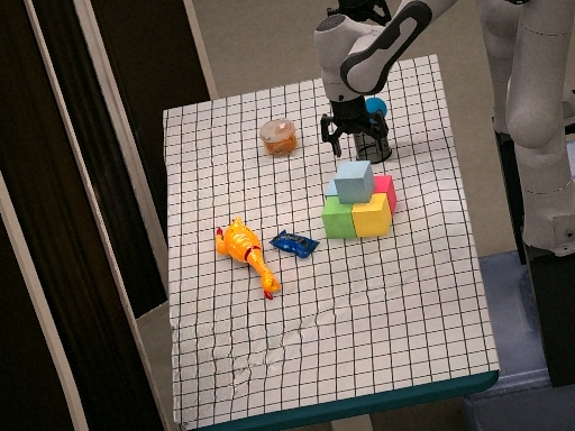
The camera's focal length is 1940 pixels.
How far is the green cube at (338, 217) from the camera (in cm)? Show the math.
Real size ≈ 7.1 cm
Edge pixels: (322, 219), (352, 216)
Size in pixels = √((352 - 322)² + (219 - 216)²) = 30 px
Depth = focal length · real size / size in pixels = 1940 · 7.1 / 30 = 459.1 cm
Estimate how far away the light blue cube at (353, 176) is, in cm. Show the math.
Real size ≈ 9.5 cm
Edge pixels: (353, 161), (355, 202)
Size in pixels = √((355 - 353)² + (202 - 161)²) = 41 px
Depth = focal length · real size / size in pixels = 1940 · 9.5 / 41 = 449.5 cm
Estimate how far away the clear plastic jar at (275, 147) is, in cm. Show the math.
Real size ≈ 8.9 cm
Edge pixels: (264, 150), (298, 142)
Size in pixels = √((298 - 264)² + (150 - 142)²) = 35 px
Depth = focal length · real size / size in pixels = 1940 · 8.9 / 35 = 493.3 cm
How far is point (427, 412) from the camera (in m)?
5.019
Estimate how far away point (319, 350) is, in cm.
410.5
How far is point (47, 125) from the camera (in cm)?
418.9
